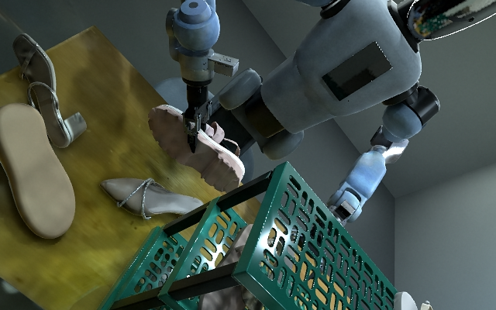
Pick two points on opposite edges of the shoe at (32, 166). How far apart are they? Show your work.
Physical size ≈ 28.0 cm
Endpoints: (10, 103), (58, 236)
Size in pixels = √((58 - 10)² + (236 - 103)²) = 141 px
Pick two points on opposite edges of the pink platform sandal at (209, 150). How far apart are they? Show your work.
Physical size ≈ 27.8 cm
Endpoints: (151, 109), (243, 175)
Size in pixels = √((243 - 151)² + (175 - 109)²) = 113 px
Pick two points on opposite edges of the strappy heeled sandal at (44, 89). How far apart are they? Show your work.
Physical size ≈ 25.5 cm
Endpoints: (15, 37), (73, 140)
Size in pixels = √((73 - 15)² + (140 - 37)²) = 118 px
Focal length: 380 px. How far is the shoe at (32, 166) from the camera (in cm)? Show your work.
Distance from the camera = focal length · physical size / size in pixels = 380 · 28.0 / 141 = 75.5 cm
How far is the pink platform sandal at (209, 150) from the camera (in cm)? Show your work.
Distance from the camera = focal length · physical size / size in pixels = 380 · 27.8 / 113 = 93.5 cm
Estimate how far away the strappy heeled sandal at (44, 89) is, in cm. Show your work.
Distance from the camera = focal length · physical size / size in pixels = 380 · 25.5 / 118 = 82.1 cm
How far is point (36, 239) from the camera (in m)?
0.751
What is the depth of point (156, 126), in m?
0.938
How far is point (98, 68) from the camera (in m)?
1.041
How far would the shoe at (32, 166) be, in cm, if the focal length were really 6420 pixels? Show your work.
Distance from the camera = focal length · physical size / size in pixels = 6420 · 28.0 / 141 = 1274.9 cm
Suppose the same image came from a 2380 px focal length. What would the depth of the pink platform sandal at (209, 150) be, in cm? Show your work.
Distance from the camera = focal length · physical size / size in pixels = 2380 · 27.8 / 113 = 585.5 cm
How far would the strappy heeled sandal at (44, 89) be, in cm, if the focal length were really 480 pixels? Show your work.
Distance from the camera = focal length · physical size / size in pixels = 480 · 25.5 / 118 = 103.7 cm
